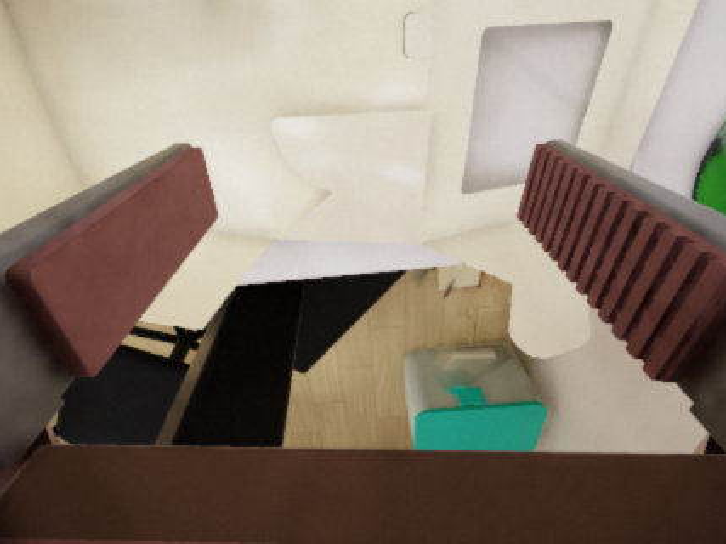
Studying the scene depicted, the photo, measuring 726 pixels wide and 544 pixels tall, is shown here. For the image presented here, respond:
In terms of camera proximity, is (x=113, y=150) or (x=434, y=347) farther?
(x=434, y=347)

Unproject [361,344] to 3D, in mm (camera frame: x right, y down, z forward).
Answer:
(-10, 302, 1494)

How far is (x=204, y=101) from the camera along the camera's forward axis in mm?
182

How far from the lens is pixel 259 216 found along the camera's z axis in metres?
0.21

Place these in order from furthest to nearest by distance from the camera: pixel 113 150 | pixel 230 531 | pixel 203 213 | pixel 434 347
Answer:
pixel 434 347 → pixel 113 150 → pixel 203 213 → pixel 230 531

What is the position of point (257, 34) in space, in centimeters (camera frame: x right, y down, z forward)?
(-5.0, -11.1, 16.6)

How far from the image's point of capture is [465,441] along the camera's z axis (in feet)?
4.48

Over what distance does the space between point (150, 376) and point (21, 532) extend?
3.565 feet

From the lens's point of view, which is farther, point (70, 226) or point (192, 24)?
point (192, 24)

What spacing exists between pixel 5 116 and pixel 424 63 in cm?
21.0

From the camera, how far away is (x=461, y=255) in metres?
0.20

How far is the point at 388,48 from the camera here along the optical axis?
0.16 meters

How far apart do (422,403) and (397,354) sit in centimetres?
27.1

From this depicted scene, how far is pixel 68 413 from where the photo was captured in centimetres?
98.9

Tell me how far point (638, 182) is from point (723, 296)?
0.089ft

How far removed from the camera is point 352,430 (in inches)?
71.86

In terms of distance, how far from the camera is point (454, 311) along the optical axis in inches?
56.12
